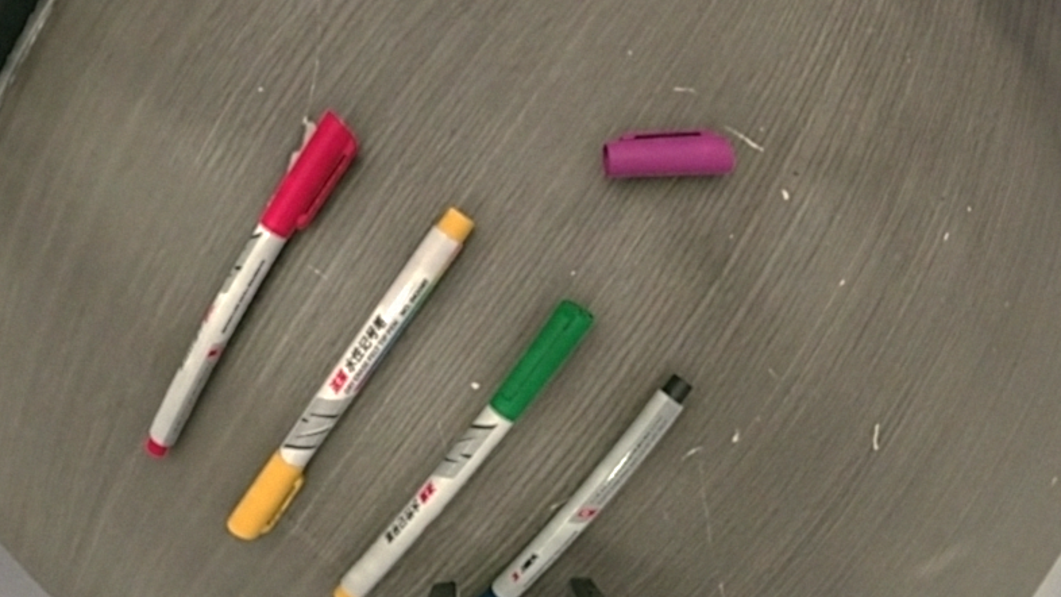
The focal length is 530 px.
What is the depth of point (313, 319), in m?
0.168
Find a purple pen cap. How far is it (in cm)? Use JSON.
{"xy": [649, 153], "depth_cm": 15.2}
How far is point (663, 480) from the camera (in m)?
0.167
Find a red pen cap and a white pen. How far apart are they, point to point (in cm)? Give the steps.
Red pen cap: pixel (284, 215), depth ≈ 15.6 cm
White pen: pixel (647, 420), depth ≈ 15.7 cm
Gap in the image plane ≈ 13.1 cm
Depth gap = 15.7 - 15.6 = 0.1 cm
Straight-line distance = √(gap in the image plane² + depth gap²) = √(13.1² + 0.1²) = 13.1 cm
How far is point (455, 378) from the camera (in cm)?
16.8
